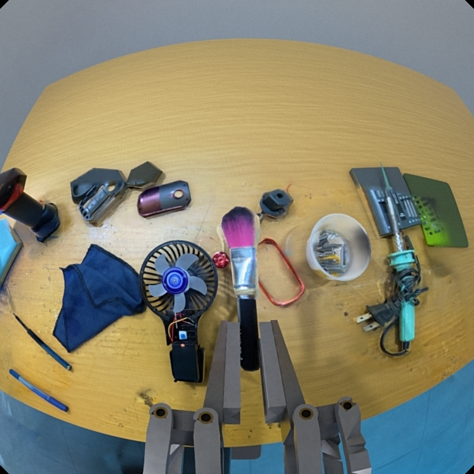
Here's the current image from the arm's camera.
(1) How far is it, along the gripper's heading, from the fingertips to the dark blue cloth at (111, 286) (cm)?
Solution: 8.0
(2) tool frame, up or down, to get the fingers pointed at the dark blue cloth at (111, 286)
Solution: down
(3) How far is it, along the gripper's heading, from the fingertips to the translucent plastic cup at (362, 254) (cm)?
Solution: 8.8
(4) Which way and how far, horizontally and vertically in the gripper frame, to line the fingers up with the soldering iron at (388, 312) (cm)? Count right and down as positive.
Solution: 15.6, 3.8
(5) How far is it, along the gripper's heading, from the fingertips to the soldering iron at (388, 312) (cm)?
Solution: 5.3
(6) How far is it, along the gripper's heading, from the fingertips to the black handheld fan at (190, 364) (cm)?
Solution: 2.6
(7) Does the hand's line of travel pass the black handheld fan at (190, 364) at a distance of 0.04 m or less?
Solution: No
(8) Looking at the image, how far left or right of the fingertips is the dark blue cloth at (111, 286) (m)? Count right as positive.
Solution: -0.145
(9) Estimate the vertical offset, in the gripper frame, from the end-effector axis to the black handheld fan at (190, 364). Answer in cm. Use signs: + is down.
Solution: 6.5
